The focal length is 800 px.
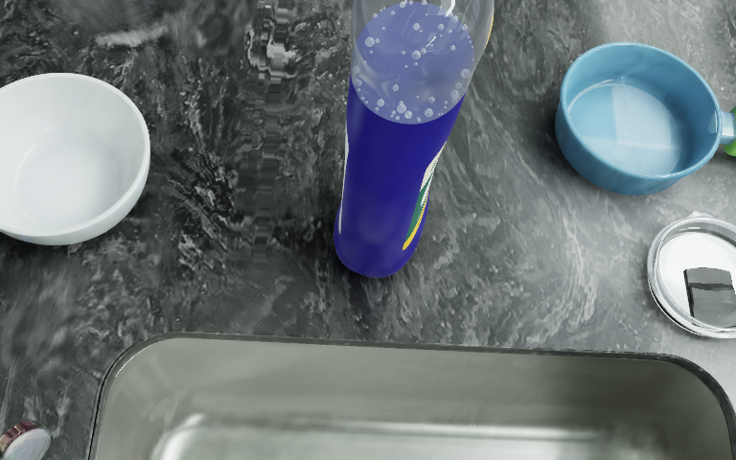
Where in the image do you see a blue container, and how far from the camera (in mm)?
(622, 135), 591 mm

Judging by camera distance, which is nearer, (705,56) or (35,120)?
(35,120)

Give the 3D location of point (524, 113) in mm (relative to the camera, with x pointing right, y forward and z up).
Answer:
(117, 597, 87)

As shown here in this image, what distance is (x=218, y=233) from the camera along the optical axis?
536 mm

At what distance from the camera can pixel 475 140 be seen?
1.914ft

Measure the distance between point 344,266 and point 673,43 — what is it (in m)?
0.33

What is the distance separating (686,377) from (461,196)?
0.20 meters

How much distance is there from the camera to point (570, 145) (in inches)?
22.14

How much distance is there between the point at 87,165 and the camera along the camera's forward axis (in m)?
0.54

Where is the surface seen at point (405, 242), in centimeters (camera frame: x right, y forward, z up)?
(2.3, 48.7, -0.8)

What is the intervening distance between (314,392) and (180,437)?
0.368ft

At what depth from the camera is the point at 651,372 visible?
55.5 cm

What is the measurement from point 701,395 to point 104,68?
48.0 centimetres

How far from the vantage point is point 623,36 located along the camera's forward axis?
2.090 feet

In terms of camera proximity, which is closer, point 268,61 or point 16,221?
point 16,221

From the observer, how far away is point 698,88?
0.58m

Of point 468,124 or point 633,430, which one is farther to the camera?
point 633,430

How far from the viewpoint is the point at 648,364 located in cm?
54.6

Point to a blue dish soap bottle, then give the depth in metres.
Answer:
(393, 38), 0.330 metres
